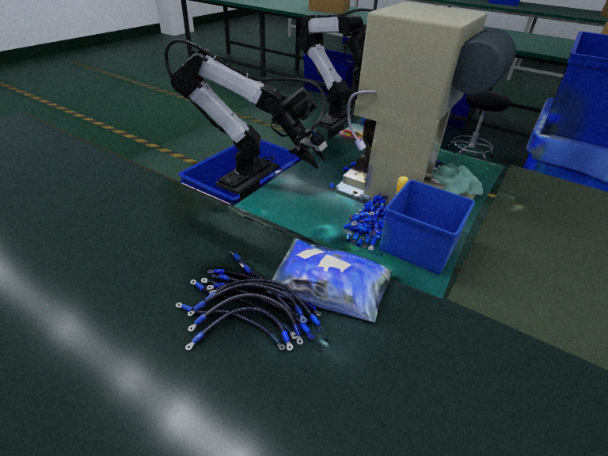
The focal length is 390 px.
The blue bin seen at 442,218 appears at a camera distance of 107.6 cm.
Of the pale green rag seen at 461,185 and the crimping press seen at 430,62, the more distant from the viewpoint is the pale green rag.
Between the black cables seen at 295,326 and the surface at 538,267, the one more in the foreground is the black cables seen at 295,326.
The range from the camera to the surface at 70,256 is 97.2 cm.
The distance from the camera to the surface at 146,240 is 103.2 cm.
In camera coordinates, the surface at 344,207 has a depth of 119.2 cm.
The depth of the surface at 499,315 is 90.0 cm.
Of the surface at 321,28 and the surface at 145,435, the camera is farther from the surface at 321,28.
